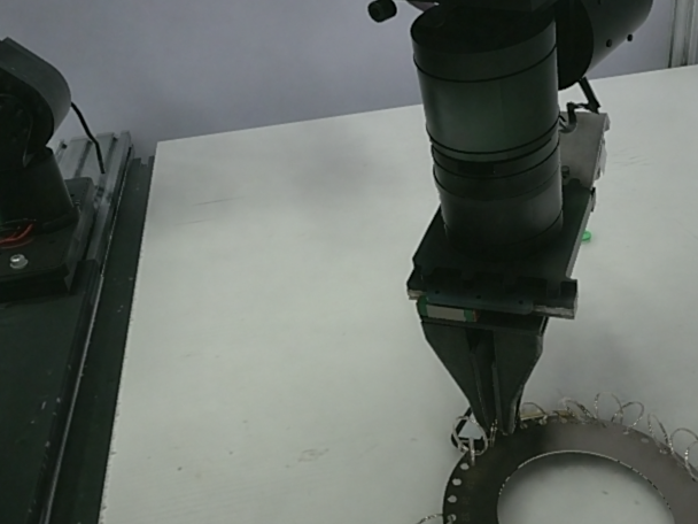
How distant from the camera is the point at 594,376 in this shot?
0.48m

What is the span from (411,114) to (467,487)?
25.46 inches

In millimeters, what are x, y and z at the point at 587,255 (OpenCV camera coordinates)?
(189, -5, 617)

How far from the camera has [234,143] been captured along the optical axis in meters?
0.94

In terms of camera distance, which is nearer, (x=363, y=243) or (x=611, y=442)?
(x=611, y=442)

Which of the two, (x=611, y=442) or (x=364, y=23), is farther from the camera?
(x=364, y=23)

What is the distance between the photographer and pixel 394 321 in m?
0.57

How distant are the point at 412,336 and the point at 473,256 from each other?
19.0 cm

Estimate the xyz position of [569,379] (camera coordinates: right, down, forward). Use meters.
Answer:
(0.138, 0.073, 0.482)

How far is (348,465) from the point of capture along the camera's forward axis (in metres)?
0.44

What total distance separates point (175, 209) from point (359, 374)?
0.34 m

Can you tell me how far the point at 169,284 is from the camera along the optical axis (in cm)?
65.7

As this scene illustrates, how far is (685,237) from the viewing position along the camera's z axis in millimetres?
624

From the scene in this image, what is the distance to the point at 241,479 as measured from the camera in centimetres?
44.4

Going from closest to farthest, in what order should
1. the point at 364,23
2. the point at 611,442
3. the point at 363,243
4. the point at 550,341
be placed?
the point at 611,442 < the point at 550,341 < the point at 363,243 < the point at 364,23

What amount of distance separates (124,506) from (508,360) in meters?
0.23

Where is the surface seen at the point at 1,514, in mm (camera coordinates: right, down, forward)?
(-190, 139, 451)

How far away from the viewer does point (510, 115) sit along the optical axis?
31.3 cm

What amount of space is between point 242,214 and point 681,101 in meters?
0.53

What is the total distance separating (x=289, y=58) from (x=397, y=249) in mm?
455

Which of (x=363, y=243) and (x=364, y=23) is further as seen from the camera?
(x=364, y=23)

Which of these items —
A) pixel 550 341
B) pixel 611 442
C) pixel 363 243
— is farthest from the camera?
pixel 363 243

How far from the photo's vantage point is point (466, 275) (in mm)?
360
